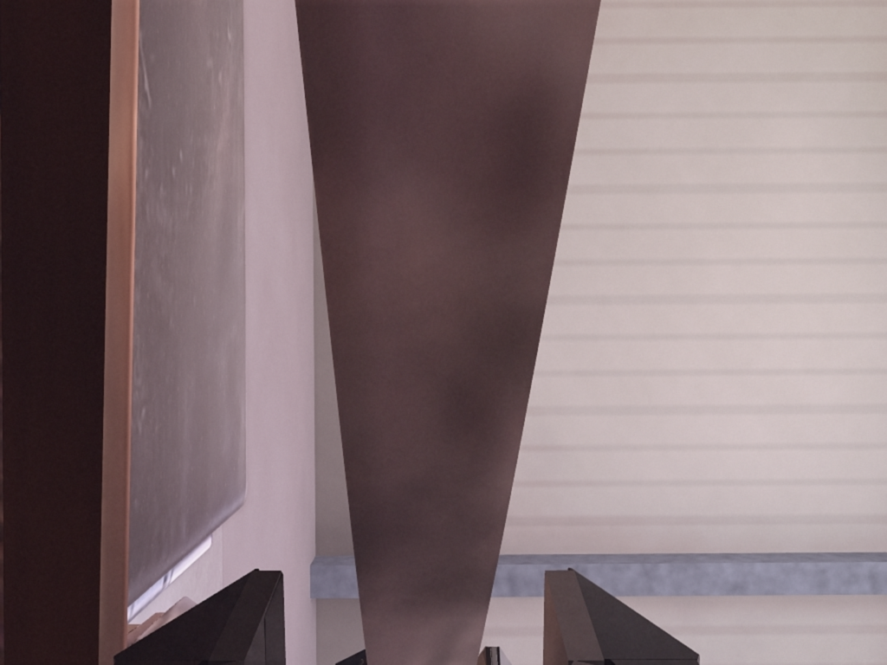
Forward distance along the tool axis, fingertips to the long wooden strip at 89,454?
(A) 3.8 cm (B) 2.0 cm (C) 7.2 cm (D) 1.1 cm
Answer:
(C) 7.2 cm
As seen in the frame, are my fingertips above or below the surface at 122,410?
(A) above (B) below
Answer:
(B) below
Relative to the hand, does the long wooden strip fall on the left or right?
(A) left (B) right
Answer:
(A) left
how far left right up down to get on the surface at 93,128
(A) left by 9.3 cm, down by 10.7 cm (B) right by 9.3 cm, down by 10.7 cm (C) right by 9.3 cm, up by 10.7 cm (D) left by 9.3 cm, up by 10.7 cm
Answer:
(D) left by 9.3 cm, up by 10.7 cm
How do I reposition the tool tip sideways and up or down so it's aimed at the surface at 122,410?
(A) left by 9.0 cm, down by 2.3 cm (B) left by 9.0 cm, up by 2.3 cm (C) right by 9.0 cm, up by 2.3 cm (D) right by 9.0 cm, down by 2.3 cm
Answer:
(B) left by 9.0 cm, up by 2.3 cm
